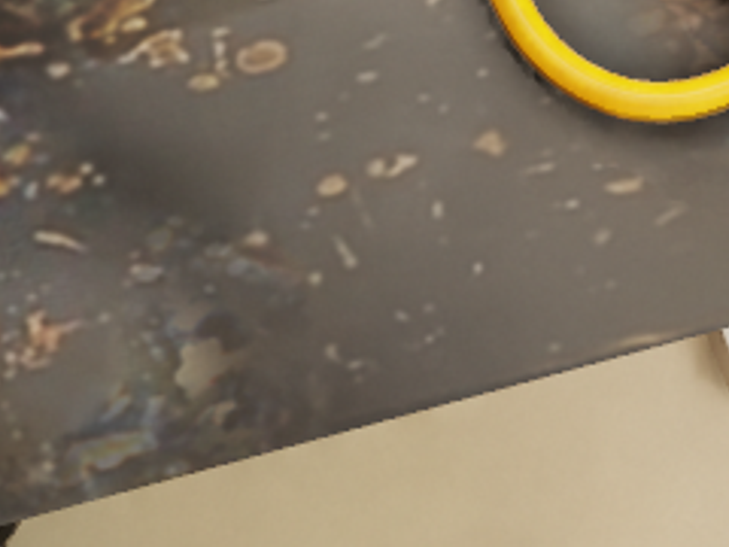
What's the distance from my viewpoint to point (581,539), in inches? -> 39.0 in
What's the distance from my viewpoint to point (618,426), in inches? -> 39.0 in
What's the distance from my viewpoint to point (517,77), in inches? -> 11.4 in
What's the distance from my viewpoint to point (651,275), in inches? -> 11.2 in
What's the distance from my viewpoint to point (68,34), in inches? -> 11.8 in
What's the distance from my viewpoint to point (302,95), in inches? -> 11.6 in
